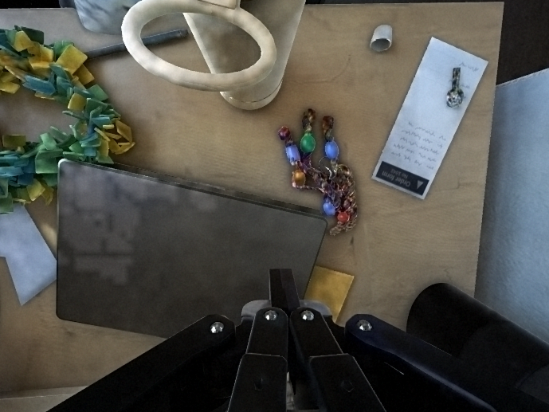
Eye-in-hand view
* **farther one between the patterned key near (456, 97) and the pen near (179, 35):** the patterned key
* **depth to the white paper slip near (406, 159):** 14 inches
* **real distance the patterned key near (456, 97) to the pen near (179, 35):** 16 inches
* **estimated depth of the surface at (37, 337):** 14 inches
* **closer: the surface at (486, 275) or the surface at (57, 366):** the surface at (57, 366)
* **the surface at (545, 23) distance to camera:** 42 inches
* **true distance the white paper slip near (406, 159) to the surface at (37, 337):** 25 inches
